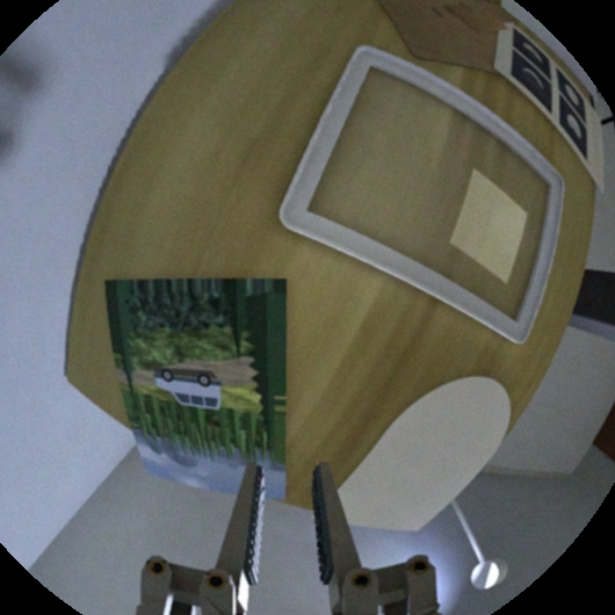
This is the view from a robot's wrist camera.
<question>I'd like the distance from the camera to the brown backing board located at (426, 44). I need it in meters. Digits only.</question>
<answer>0.124</answer>
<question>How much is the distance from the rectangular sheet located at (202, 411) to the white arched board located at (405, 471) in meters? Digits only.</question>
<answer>0.188</answer>
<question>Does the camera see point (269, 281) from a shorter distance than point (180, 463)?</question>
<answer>yes</answer>
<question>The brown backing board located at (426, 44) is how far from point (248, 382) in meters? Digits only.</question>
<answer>0.323</answer>
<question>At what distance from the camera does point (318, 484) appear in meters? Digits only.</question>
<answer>0.092</answer>
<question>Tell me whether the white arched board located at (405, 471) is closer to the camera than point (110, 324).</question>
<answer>no</answer>
